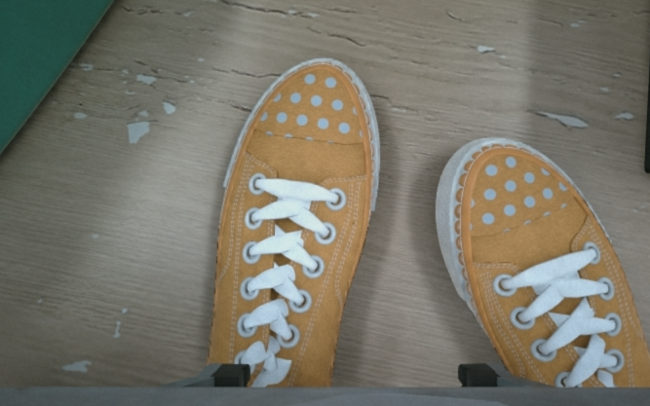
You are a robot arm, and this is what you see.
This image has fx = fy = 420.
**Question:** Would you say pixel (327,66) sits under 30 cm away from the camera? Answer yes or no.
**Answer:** Yes

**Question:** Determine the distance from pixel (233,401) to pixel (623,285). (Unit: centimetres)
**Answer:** 21.0 cm

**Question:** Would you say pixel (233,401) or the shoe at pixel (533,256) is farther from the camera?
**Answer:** The shoe at pixel (533,256)

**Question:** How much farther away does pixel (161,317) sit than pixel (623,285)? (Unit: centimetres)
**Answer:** 5.2 cm

